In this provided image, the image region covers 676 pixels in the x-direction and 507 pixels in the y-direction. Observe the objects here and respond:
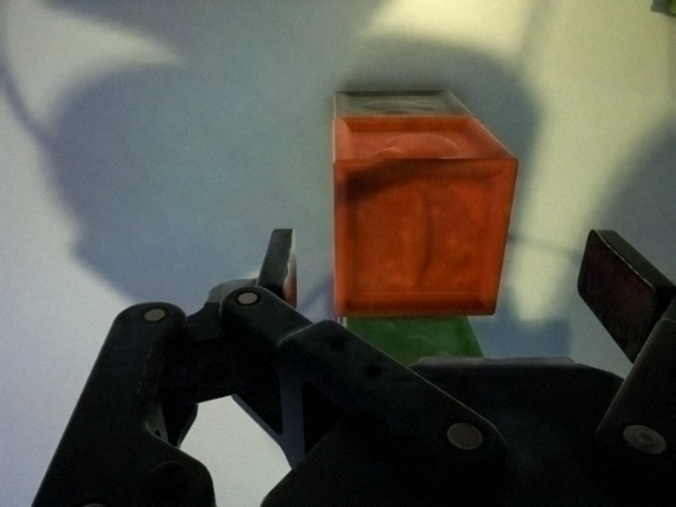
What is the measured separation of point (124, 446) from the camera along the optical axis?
0.08 meters

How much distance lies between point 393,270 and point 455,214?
27 millimetres

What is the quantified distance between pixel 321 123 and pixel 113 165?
10.5cm

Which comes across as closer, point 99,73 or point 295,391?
point 295,391

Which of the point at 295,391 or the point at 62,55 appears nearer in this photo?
the point at 295,391

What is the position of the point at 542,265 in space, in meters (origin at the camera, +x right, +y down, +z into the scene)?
(0.112, 0.006, 0.293)

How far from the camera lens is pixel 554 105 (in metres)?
0.25

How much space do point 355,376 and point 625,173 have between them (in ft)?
0.79

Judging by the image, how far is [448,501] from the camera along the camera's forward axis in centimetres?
7.3

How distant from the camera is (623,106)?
0.833 feet

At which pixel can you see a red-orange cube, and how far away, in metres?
(444, 217), 0.164 metres

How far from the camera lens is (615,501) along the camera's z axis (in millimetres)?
73

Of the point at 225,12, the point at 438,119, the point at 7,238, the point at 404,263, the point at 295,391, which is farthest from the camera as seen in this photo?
the point at 7,238

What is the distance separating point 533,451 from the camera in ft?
0.26

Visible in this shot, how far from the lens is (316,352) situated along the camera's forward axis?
0.09 metres

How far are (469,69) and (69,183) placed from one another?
20.1cm

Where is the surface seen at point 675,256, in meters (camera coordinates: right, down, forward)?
(0.184, 0.002, 0.291)

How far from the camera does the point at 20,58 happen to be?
0.24m
